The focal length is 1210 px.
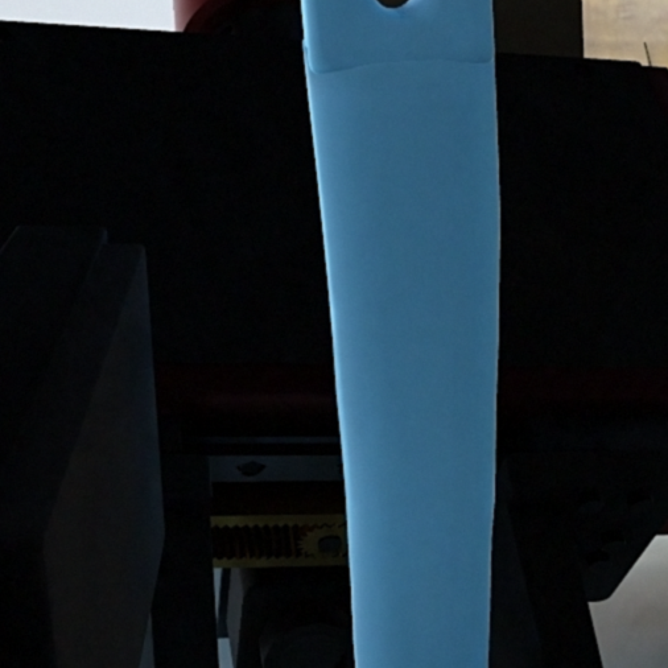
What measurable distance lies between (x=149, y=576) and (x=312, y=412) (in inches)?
3.47

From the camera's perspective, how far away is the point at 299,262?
0.629 feet

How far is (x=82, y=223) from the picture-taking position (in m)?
0.19

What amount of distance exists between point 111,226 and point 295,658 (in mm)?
80

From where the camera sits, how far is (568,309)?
19.5 centimetres

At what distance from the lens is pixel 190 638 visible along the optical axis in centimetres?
15.8

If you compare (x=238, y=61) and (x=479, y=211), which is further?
(x=238, y=61)

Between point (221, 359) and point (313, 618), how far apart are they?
0.179ft

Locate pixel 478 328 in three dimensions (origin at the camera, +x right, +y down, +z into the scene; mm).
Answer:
(13, -1, 106)

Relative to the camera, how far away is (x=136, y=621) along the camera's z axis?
0.09 metres

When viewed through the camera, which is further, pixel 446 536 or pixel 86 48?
pixel 86 48

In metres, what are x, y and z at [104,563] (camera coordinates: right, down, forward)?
(-0.014, 0.014, 0.073)

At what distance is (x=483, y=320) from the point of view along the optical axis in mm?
106

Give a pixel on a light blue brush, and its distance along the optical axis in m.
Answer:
(415, 367), 0.107 m

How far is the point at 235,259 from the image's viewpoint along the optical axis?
0.19 metres

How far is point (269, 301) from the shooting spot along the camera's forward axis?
18.6cm

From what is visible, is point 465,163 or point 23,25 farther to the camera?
point 23,25
